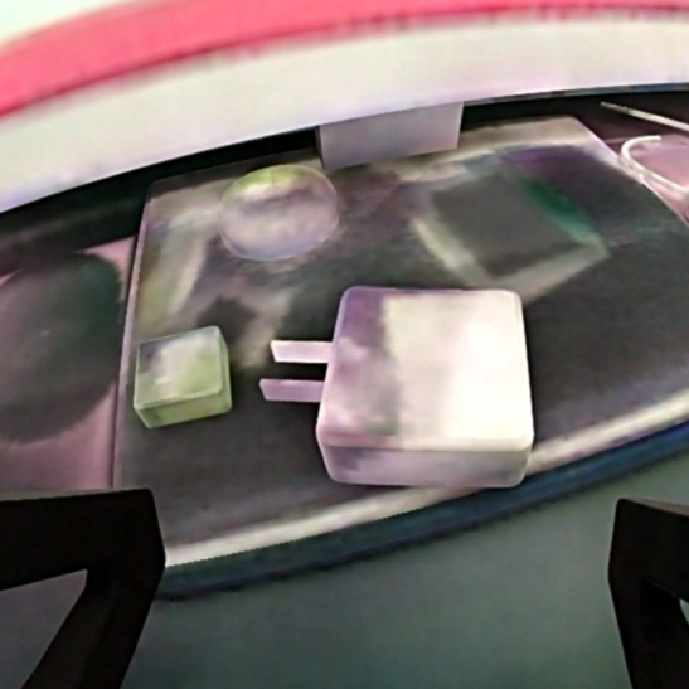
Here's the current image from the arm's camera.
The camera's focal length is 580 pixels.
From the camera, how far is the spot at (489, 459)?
about 11.5cm
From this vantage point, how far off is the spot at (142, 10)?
about 8.1cm
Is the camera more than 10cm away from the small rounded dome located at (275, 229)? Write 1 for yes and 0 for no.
1
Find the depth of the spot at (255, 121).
about 9.9cm
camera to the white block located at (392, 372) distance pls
about 12.7cm
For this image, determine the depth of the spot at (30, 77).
about 8.3cm
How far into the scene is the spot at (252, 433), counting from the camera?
about 14.2cm
